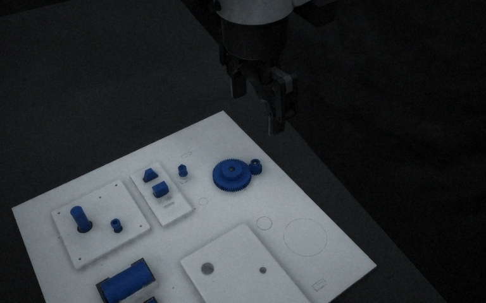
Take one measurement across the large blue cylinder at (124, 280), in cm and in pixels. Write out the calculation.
True span ≈ 3.1 cm
Opposite edges: (120, 272), (132, 294)
Span in the image = √((132 - 120)² + (294 - 272)²) = 25 px
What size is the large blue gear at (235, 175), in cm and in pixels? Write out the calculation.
True span ≈ 6.1 cm
Opposite edges: (212, 175), (251, 175)
Span in the image = 251 - 212 = 39 px
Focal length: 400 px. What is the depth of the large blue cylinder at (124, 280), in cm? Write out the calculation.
Depth = focal length · true span / span in the image = 400 · 3.1 / 25 = 49.6 cm
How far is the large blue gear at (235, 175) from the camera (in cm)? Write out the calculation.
Depth = focal length · true span / span in the image = 400 · 6.1 / 39 = 62.6 cm
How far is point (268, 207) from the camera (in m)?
0.612
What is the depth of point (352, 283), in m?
0.529
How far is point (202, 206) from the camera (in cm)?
61.5
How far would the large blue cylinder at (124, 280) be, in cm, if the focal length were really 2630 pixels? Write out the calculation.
Depth = focal length · true span / span in the image = 2630 · 3.1 / 25 = 326.1 cm
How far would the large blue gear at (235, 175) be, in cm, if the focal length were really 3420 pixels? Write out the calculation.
Depth = focal length · true span / span in the image = 3420 · 6.1 / 39 = 534.9 cm
